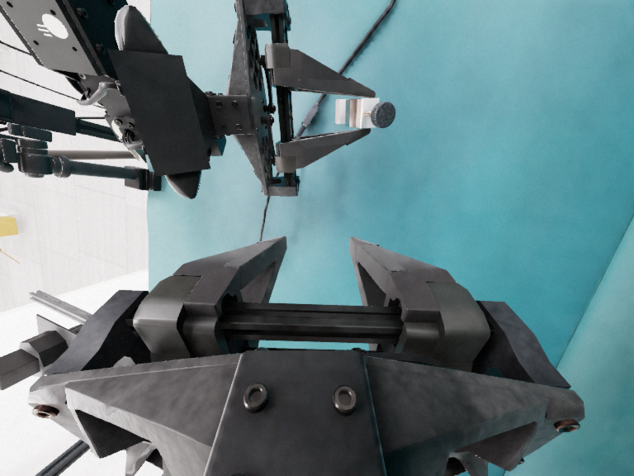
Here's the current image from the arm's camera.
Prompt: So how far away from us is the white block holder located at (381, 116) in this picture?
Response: 17.7cm

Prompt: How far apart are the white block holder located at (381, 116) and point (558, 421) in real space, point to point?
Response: 18.8cm

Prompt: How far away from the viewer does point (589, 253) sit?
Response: 25.8cm

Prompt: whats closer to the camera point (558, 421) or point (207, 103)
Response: point (558, 421)

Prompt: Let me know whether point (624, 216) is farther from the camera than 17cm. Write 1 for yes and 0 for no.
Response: 1

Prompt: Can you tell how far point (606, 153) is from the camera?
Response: 23.9cm

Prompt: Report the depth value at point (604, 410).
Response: 24.5cm

